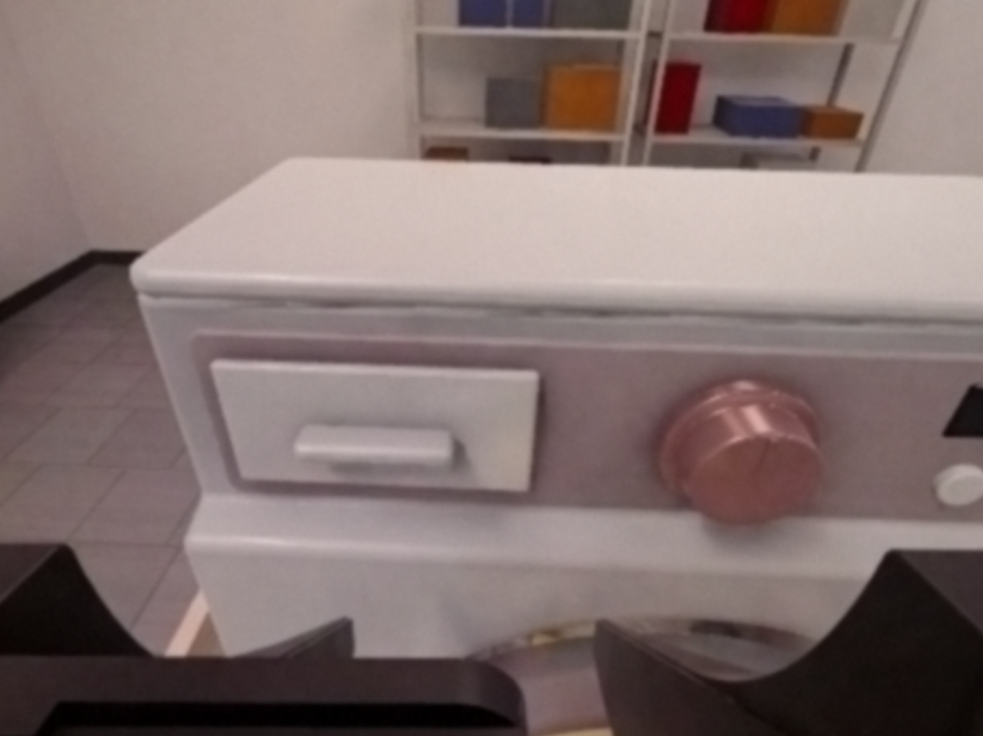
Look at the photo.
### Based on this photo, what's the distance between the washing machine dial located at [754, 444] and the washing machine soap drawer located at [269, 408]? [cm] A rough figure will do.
~15 centimeters

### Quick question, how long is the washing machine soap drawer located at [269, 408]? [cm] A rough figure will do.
~10 centimeters

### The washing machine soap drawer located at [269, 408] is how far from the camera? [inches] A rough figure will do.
~7 inches

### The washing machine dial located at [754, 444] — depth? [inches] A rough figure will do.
~6 inches

